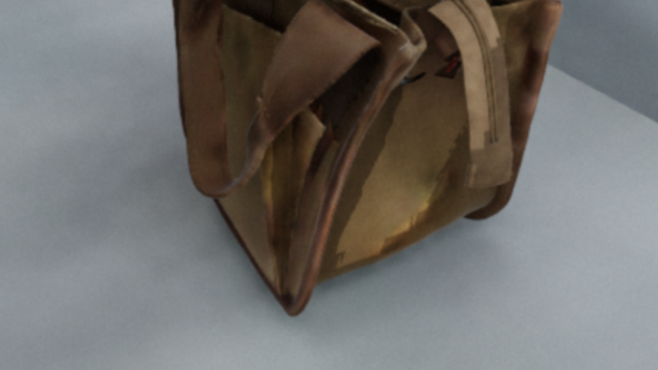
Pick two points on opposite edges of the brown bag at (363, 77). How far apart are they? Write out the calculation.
Physical size ≈ 20.4 cm
Edge pixels: (178, 100), (548, 55)
Apparent size = √((548 - 178)² + (100 - 55)²) = 373 px
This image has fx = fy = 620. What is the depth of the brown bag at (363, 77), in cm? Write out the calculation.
Depth = focal length × physical size / apparent size = 620 × 20.4 / 373 = 33.9 cm
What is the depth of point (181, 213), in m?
0.456
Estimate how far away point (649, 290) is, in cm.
41.1
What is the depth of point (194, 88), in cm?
34.7
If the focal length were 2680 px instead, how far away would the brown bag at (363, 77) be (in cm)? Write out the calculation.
Depth = focal length × physical size / apparent size = 2680 × 20.4 / 373 = 146.6 cm
